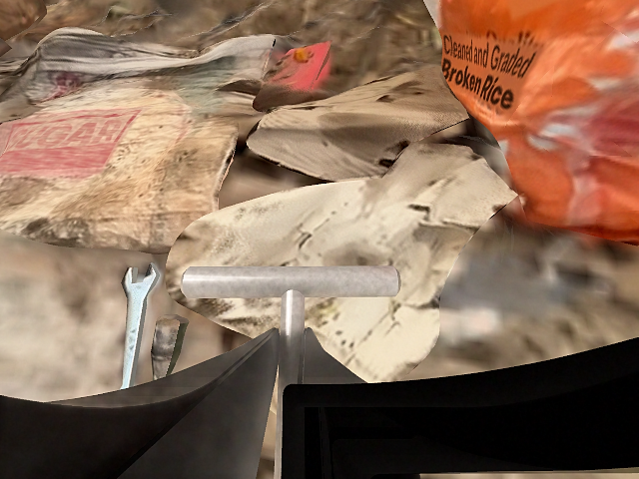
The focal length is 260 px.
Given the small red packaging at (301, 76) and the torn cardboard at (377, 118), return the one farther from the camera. the small red packaging
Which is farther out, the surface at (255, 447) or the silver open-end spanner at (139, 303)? The more distant is the silver open-end spanner at (139, 303).
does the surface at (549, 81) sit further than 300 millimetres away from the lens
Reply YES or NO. NO
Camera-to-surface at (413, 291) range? I'd estimate 196 millimetres.
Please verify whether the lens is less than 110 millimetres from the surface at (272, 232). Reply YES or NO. NO
